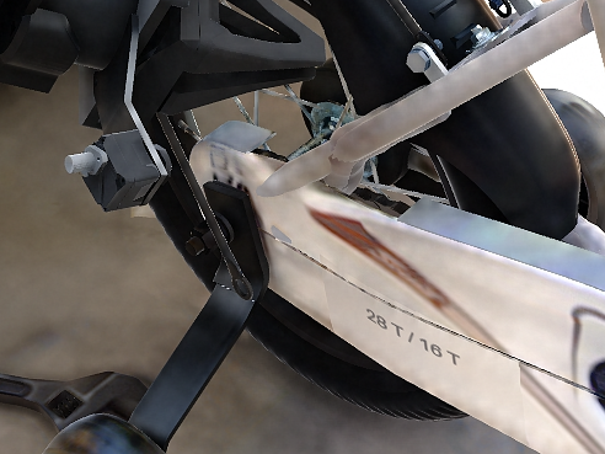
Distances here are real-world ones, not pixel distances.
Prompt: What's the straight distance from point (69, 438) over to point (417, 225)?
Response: 24.0 cm

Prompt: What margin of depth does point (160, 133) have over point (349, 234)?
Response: 19.5 cm

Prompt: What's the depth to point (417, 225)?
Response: 108.8 cm

